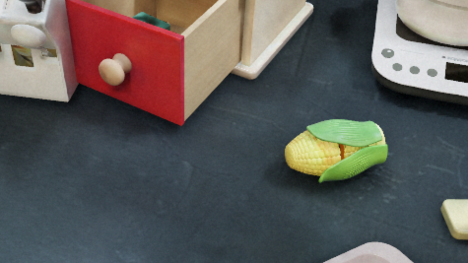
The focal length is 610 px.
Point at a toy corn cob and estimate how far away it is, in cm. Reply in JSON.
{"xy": [342, 127], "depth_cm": 46.1}
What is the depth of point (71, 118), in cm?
54.7
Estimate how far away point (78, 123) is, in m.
0.541
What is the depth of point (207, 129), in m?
0.532
